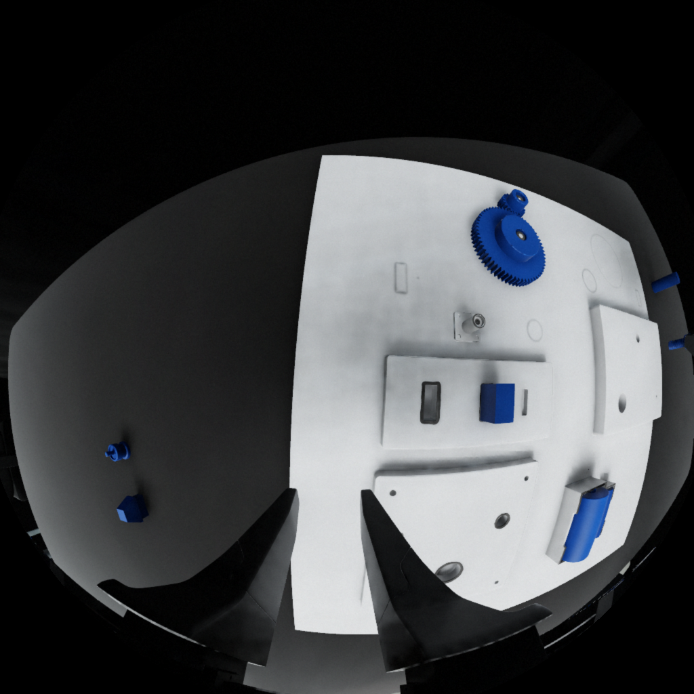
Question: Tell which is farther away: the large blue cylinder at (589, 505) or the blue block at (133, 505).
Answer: the blue block

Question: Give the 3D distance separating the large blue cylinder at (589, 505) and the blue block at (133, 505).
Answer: 334 millimeters

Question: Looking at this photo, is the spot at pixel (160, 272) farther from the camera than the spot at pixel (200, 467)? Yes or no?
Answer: yes

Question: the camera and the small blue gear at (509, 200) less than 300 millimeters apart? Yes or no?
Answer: yes

